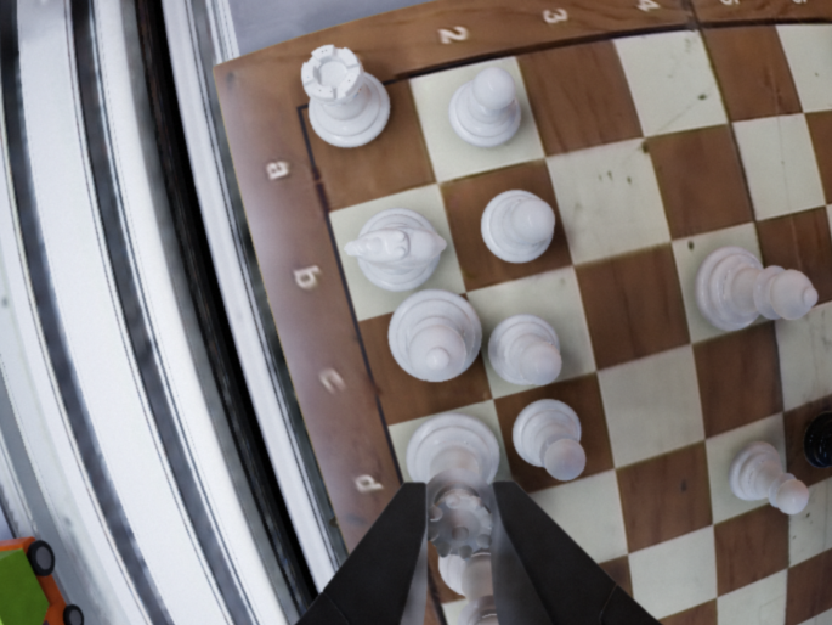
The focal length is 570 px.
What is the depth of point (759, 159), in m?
0.12
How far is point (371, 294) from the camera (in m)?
0.13
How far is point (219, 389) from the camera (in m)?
0.17
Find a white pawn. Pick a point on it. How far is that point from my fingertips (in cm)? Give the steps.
Where the fingertips would meet: pixel (451, 504), depth ≈ 10.2 cm
White pawn: pixel (510, 225), depth ≈ 11.0 cm
Forward = object depth - fingertip depth = 11.0 - 10.2 = 0.8 cm
Right of the fingertips ≈ 1.2 cm
Down from the fingertips ≈ -5.3 cm
Distance = √(forward² + right² + down²) = √(0.8² + 1.2² + (-5.3)²) = 5.5 cm
